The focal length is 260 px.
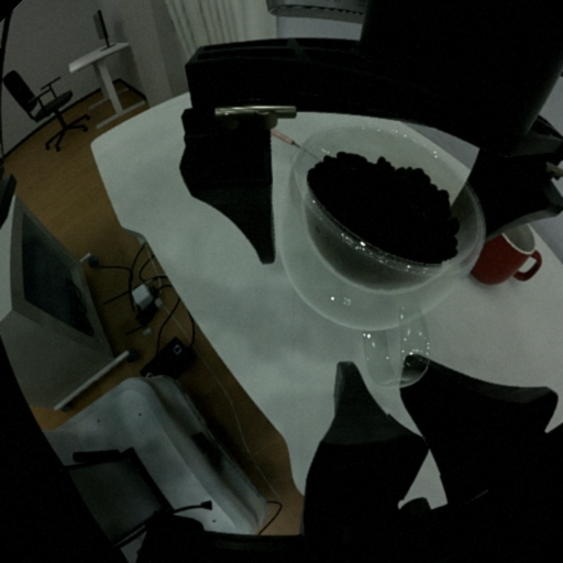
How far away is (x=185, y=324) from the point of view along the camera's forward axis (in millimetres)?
1046

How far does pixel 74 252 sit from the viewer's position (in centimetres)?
122.7

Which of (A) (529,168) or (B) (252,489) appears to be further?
(B) (252,489)

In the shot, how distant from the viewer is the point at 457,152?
432mm

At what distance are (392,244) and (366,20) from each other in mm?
82

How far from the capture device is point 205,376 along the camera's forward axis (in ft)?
3.12

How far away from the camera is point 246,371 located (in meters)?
0.26

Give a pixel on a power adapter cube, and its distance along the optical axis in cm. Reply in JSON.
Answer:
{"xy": [142, 294], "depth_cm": 101.0}

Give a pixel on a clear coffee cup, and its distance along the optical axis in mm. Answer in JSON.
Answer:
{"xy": [334, 290], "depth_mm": 97}

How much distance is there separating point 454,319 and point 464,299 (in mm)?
37

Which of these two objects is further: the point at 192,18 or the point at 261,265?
the point at 192,18

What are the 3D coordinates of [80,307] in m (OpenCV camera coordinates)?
(-0.874, 0.113, 0.914)

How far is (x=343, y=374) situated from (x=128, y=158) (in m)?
0.55

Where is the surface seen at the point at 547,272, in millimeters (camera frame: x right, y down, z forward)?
(492, -17, 311)

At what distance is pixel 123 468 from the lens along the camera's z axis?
409mm

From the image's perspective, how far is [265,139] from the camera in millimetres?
63

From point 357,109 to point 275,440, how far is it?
1005 millimetres

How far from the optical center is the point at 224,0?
43.4 centimetres

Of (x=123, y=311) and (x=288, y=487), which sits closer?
(x=288, y=487)
